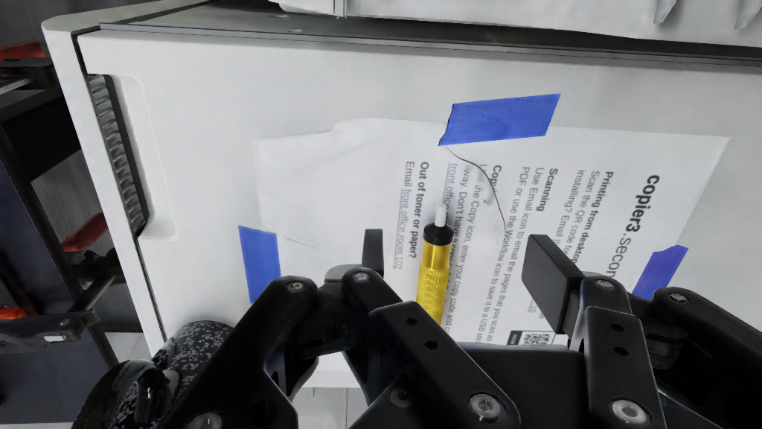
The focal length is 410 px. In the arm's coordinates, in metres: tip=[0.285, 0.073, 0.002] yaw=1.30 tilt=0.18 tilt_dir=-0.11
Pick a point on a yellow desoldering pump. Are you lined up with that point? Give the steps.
Yellow desoldering pump: pixel (437, 232)
Where the gripper would land: (425, 163)
Gap right in the image ≈ 0.009 m
Gap up in the image ≈ -0.038 m
Image right, in the arm's axes = (cos(yaw), sin(yaw)) = (cos(1.30), sin(1.30)) = (0.267, 0.964)
Image up, in the arm's axes = (-sin(yaw), cos(yaw)) = (-0.964, 0.267)
Move = gap right × image right + gap up × image up = 0.009 × (0.267, 0.964) + (-0.038) × (-0.964, 0.267) = (0.039, -0.001) m
New position = tip + move = (0.285, 0.073) + (0.039, -0.001) = (0.324, 0.072) m
Length of the move = √(0.039² + (-0.001)²) = 0.039 m
Lined up (within 0.02 m)? 0.039 ≥ 0.02, so no
